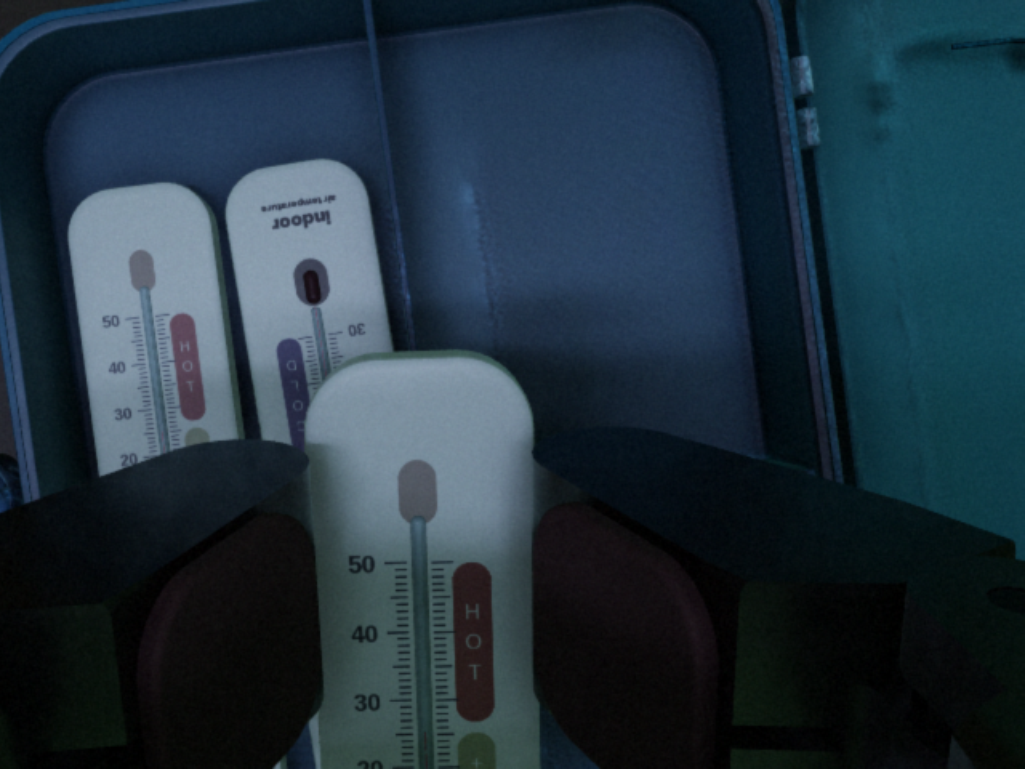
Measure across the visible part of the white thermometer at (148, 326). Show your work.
True span ~ 3.1 cm
Opposite edges: (80, 335), (228, 316)
Span in the image = sqrt((228 - 80)**2 + (335 - 316)**2) = 149 px
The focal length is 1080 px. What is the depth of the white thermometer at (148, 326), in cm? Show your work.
Distance from the camera = focal length * true span / span in the image = 1080 * 3.1 / 149 = 22.5 cm
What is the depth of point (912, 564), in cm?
10.1
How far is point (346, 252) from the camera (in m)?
0.227
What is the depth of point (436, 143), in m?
0.236
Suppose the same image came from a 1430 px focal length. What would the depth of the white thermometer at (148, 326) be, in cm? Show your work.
Distance from the camera = focal length * true span / span in the image = 1430 * 3.1 / 149 = 29.8 cm
